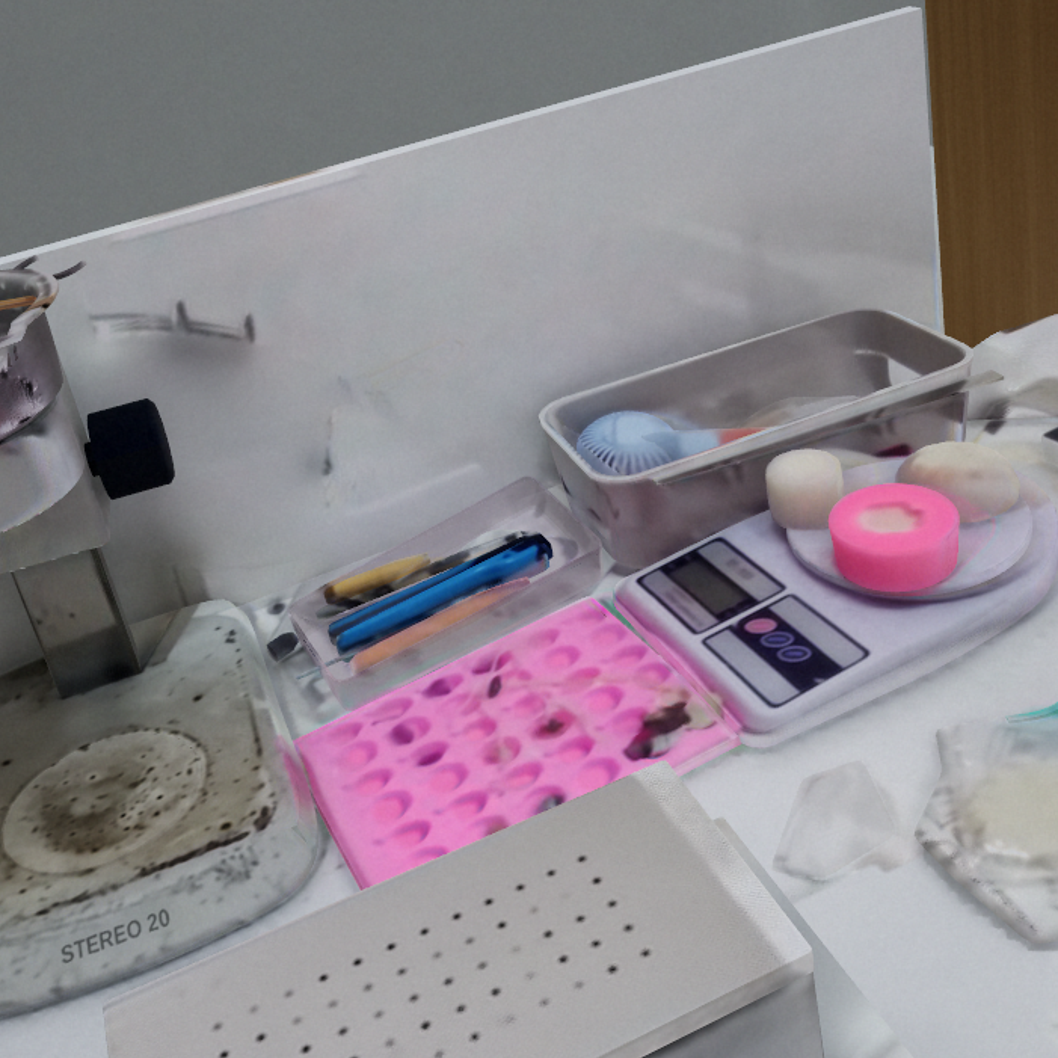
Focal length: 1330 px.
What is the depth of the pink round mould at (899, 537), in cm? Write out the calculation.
Physical size ≈ 6.1 cm
Edge pixels: (831, 537), (958, 537)
Apparent size = 958 − 831 = 127 px
Depth = focal length × physical size / apparent size = 1330 × 6.1 / 127 = 63.9 cm
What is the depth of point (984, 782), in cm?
55.6
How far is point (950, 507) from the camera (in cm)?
66.7
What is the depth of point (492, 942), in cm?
36.0
